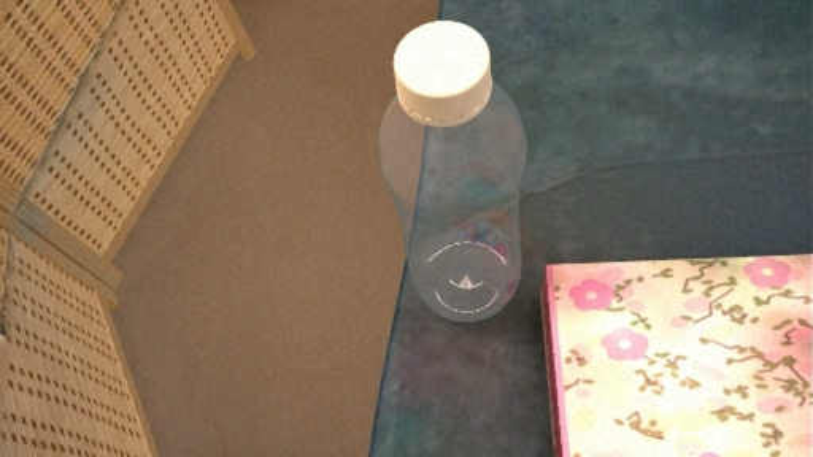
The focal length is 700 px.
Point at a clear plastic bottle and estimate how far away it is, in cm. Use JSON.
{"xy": [469, 180], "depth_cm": 23.6}
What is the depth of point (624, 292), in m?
0.313
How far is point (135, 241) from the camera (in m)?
1.265
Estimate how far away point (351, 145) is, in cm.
130.6
